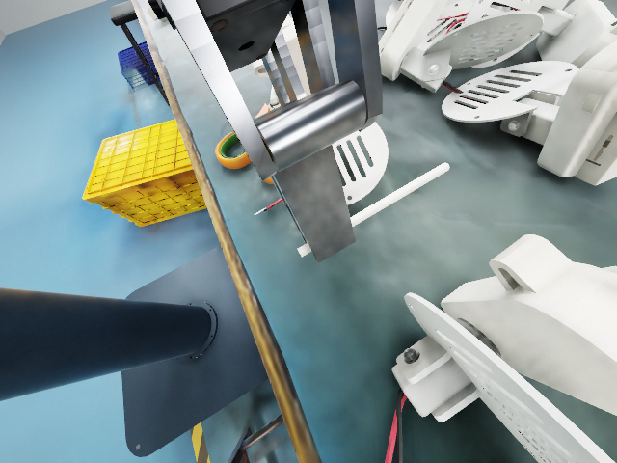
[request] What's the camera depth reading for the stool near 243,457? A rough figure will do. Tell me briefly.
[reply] Its depth is about 25 inches.
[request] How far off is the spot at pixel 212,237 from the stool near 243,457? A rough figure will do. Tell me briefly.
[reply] Around 37 inches.
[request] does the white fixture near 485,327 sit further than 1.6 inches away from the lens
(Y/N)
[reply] Y
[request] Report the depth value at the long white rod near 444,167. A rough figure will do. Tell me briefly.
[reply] It's about 4 inches away.
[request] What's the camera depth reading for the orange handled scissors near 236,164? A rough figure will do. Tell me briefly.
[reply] Maybe 7 inches.
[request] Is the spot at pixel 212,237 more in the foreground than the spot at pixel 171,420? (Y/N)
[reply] N
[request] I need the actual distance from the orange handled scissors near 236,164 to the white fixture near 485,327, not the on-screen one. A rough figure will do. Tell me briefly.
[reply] That's roughly 8 inches.
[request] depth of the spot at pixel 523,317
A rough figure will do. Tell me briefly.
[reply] Roughly 2 inches.
